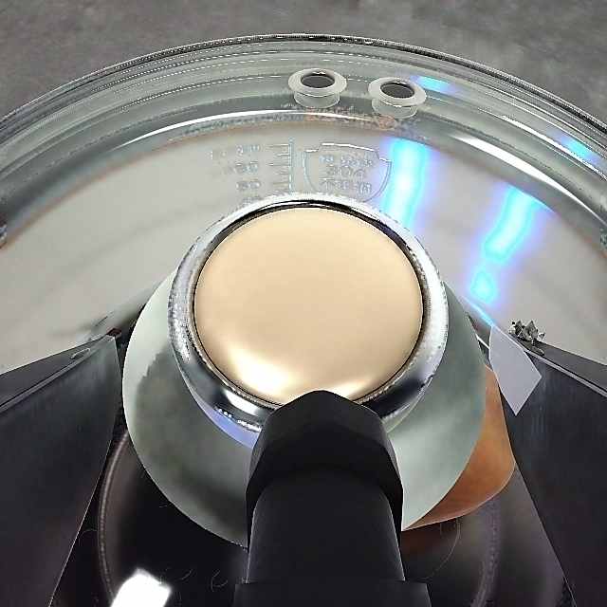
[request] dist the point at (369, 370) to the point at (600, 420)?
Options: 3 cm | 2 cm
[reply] 3 cm
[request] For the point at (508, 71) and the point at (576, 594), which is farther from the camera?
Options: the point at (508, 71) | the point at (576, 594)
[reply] the point at (508, 71)
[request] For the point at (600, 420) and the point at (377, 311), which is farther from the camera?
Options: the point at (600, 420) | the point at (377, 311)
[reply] the point at (377, 311)
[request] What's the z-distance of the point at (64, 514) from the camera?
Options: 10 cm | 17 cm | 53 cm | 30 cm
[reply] 10 cm
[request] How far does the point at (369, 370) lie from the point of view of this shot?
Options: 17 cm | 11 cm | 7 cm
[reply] 11 cm
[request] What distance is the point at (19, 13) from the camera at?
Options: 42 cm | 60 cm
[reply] 42 cm
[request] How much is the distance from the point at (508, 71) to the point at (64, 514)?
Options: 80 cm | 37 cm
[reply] 37 cm
